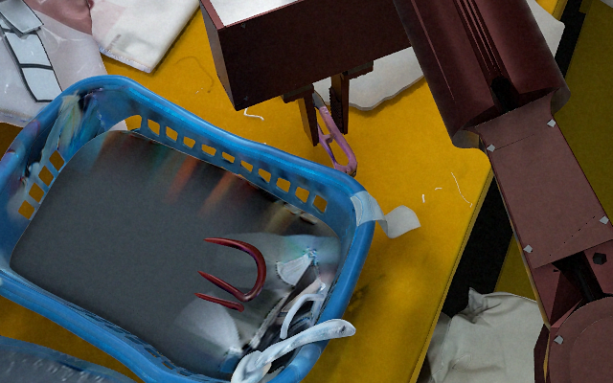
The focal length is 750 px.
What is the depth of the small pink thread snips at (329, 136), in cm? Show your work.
True span ≈ 2.1 cm
Edge pixels: (319, 142), (339, 131)
Apparent span = √((339 - 319)² + (142 - 131)²) = 23 px
Distance = focal length · true span / apparent span = 750 · 2.1 / 23 = 68.5 cm
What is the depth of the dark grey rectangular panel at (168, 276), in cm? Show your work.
True span ≈ 15.9 cm
Edge pixels: (135, 336), (229, 170)
Apparent span = √((229 - 135)² + (336 - 170)²) = 191 px
Distance = focal length · true span / apparent span = 750 · 15.9 / 191 = 62.4 cm
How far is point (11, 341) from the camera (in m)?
0.565
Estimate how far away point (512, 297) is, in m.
0.888
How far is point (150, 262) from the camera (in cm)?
60.9
